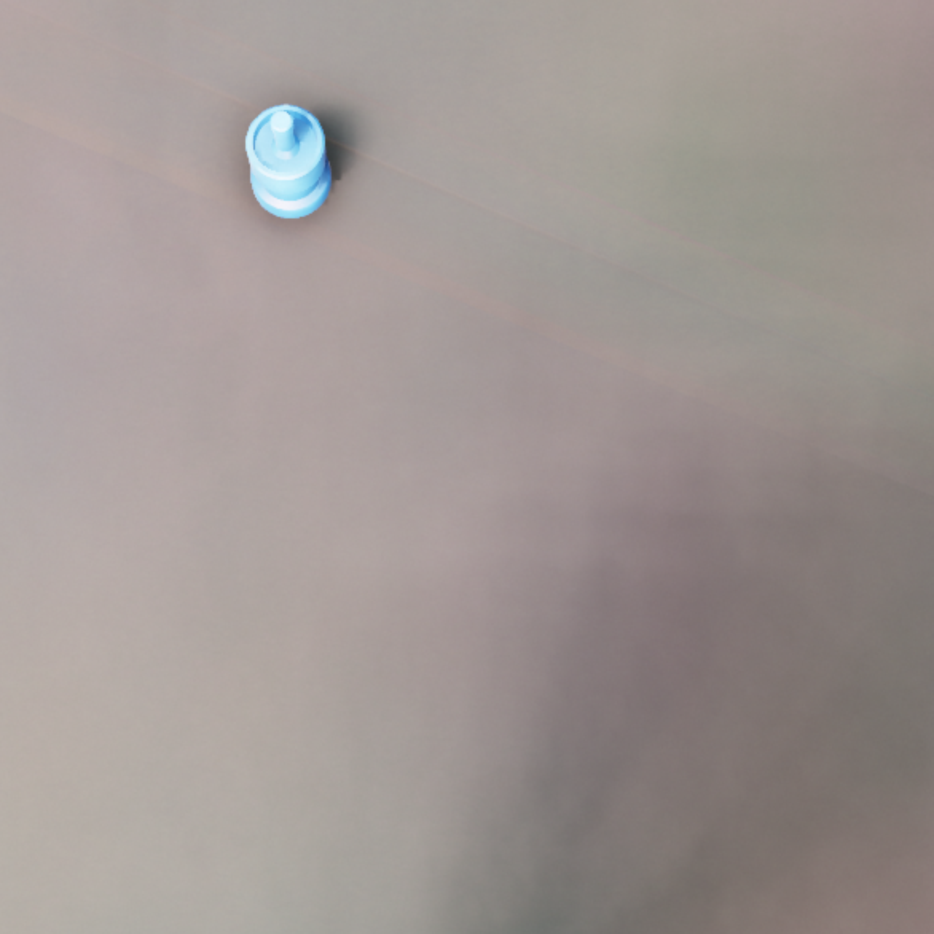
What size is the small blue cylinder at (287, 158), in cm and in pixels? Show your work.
Physical size ≈ 1.9 cm
Endpoints: (276, 105), (299, 216)
Apparent size = sqrt((299 - 276)^2 + (216 - 105)^2) = 113 px
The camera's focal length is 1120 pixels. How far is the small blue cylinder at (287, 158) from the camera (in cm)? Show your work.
Distance from the camera = focal length * physical size / apparent size = 1120 * 1.9 / 113 = 18.8 cm
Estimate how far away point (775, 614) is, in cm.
19.1
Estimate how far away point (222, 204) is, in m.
0.200
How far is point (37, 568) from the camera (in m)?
0.195
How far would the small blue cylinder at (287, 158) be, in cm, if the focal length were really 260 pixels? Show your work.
Distance from the camera = focal length * physical size / apparent size = 260 * 1.9 / 113 = 4.4 cm
